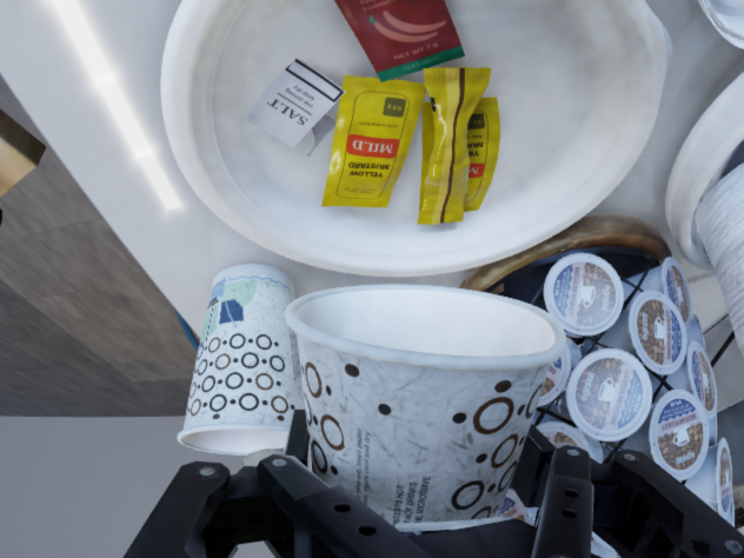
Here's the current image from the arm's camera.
Need the left-right offset of the surface at column 476, row 75 wrt the fingertips.

Right 3.0cm

Would a 5.5cm advance of the TCP along its approach vector fall short of the surface at column 402, row 228? Yes or no?

Yes

How far is the surface at column 241, row 390 beyond where the jaws currently end, along the gripper axis?

7.3cm

Lateral shift needed to align the end effector with the surface at column 241, row 390?

Left 7.6cm

From where this photo was taken, how far away is the surface at column 476, row 75?

14.6cm

Up-down offset from the TCP line to the surface at column 402, row 228, per the wrist camera?

Up 7.5cm

Vertically, in the gripper's view, how far is the surface at column 476, row 75 from the jaws' center line?

Up 13.9cm

